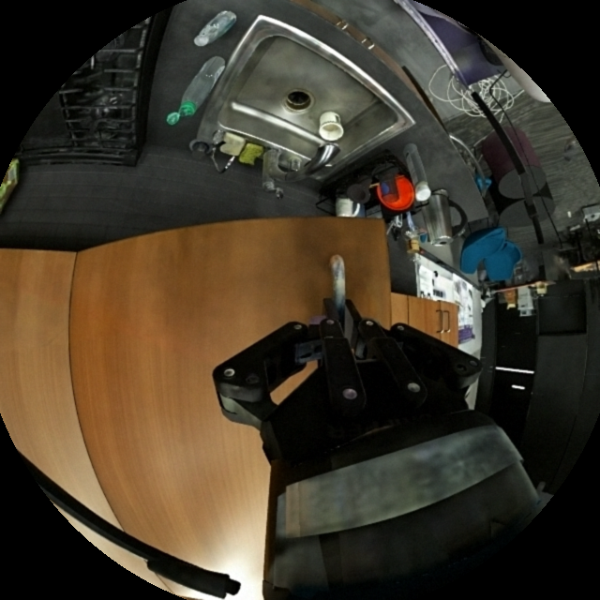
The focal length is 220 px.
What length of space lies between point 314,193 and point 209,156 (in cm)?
48.6

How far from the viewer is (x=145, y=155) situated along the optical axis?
519mm

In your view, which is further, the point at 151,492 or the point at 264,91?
the point at 264,91

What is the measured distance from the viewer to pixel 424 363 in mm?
104

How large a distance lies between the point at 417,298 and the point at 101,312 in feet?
3.01

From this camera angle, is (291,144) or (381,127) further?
(291,144)

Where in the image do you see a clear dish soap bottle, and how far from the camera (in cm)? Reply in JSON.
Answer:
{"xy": [190, 95], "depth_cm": 25.7}

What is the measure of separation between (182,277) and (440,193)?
43.12 inches

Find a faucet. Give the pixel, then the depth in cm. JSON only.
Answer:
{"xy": [271, 165], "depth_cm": 63.3}

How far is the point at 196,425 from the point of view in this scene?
0.18 metres

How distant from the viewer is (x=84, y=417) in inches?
7.70

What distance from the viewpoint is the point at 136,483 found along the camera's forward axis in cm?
17.9

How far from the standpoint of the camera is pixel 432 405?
66 mm

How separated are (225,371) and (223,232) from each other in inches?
6.48

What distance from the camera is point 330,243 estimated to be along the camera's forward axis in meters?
0.20

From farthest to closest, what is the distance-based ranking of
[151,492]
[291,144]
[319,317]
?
[291,144], [151,492], [319,317]

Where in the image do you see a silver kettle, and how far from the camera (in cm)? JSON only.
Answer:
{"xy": [441, 206], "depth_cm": 80.3}

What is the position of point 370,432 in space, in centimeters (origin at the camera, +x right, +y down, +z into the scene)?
(1.5, 2.8, 3.9)

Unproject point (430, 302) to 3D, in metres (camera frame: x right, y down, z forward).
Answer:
(0.573, 0.010, 0.852)

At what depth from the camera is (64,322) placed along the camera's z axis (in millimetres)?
208
